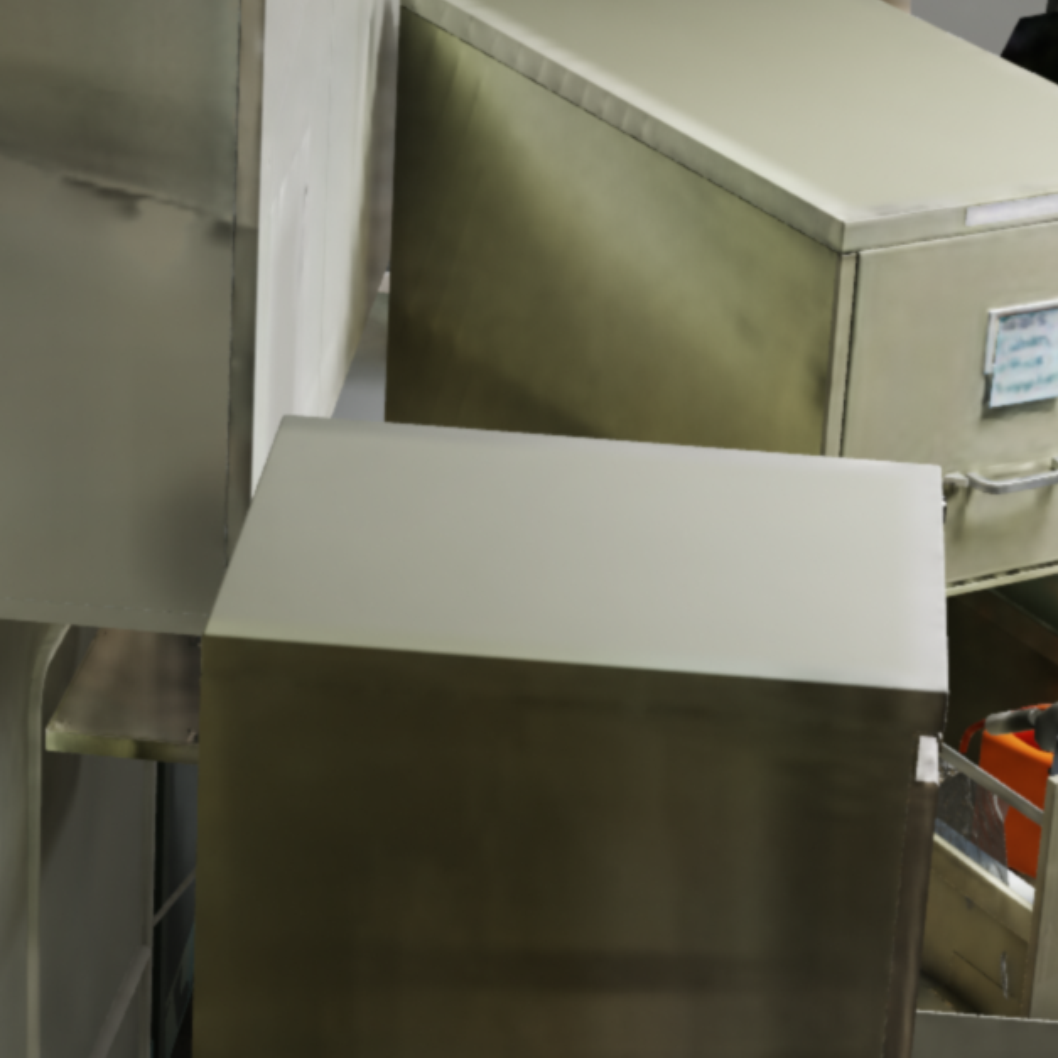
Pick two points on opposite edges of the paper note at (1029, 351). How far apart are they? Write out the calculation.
Physical size ≈ 7.5 cm
Edge pixels: (1028, 401), (1031, 312)
Size in pixels = √((1031 − 1028)² + (401 − 312)²) = 89 px
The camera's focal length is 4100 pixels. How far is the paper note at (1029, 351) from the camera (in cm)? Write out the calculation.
Distance from the camera = focal length × physical size ÷ size in pixels = 4100 × 7.5 ÷ 89 = 345.5 cm
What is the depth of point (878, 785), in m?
2.615
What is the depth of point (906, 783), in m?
2.614
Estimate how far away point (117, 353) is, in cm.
301.8
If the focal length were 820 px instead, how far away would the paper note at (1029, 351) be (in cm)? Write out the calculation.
Distance from the camera = focal length × physical size ÷ size in pixels = 820 × 7.5 ÷ 89 = 69.1 cm
